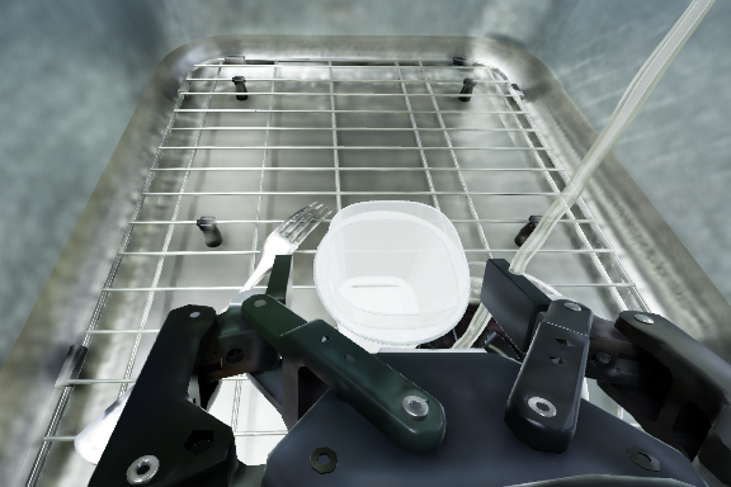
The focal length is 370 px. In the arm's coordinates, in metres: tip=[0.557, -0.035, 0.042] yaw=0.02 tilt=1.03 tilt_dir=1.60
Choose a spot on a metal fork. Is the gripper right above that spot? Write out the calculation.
Metal fork: at (268, 251)
Spot straight below the gripper: (370, 314)
Offset right in the image ≈ -0.062 m
Offset up in the image ≈ 0.039 m
Image right, in the arm's axes = (cos(yaw), sin(yaw)) = (cos(0.02), sin(0.02)) = (1.000, 0.020)
Image up, in the arm's axes = (-sin(yaw), cos(yaw)) = (-0.020, 1.000)
Move = offset right * image right + offset up * image up = -0.062 * (1.000, 0.020) + 0.039 * (-0.020, 1.000) = (-0.063, 0.038) m
Target = tip + move = (0.557, -0.035) + (-0.063, 0.038) = (0.494, 0.003) m
Distance to move = sqrt((-0.063)^2 + 0.038^2) = 0.074 m
Lined up (within 0.02 m)? 0.074 >= 0.02, so no
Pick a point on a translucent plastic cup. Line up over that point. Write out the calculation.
Translucent plastic cup: at (406, 236)
Spot straight below the gripper: (370, 314)
Offset right in the image ≈ 0.019 m
Offset up in the image ≈ 0.030 m
Image right, in the arm's axes = (cos(yaw), sin(yaw)) = (cos(0.02), sin(0.02)) = (1.000, 0.020)
Image up, in the arm's axes = (-sin(yaw), cos(yaw)) = (-0.020, 1.000)
Move = offset right * image right + offset up * image up = 0.019 * (1.000, 0.020) + 0.030 * (-0.020, 1.000) = (0.018, 0.030) m
Target = tip + move = (0.557, -0.035) + (0.018, 0.030) = (0.575, -0.005) m
Distance to move = sqrt(0.018^2 + 0.030^2) = 0.035 m
Lined up already (within 0.02 m)? 0.035 >= 0.02, so no
